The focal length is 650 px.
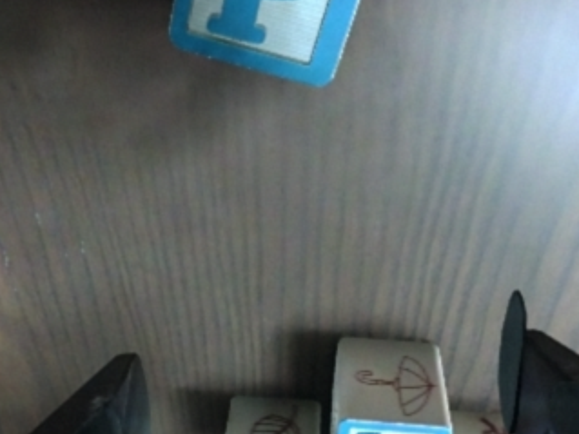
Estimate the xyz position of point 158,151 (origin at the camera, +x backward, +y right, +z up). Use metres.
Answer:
(-0.162, -0.033, 0.016)

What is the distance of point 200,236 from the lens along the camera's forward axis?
0.581ft

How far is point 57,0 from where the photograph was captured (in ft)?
0.461

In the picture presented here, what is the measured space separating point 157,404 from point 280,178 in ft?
0.339

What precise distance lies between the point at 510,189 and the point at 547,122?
19mm

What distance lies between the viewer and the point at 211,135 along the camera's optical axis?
0.519ft

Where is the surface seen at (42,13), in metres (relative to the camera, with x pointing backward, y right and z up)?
(-0.142, -0.055, 0.045)

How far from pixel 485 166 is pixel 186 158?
74 millimetres

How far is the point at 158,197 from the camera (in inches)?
6.69

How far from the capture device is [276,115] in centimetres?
15.4

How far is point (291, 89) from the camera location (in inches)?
5.90

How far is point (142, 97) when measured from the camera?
0.153 metres

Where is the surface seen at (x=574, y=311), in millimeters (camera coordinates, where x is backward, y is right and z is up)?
(-185, 80, -27)

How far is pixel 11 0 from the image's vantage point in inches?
5.55

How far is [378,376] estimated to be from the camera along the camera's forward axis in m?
0.183
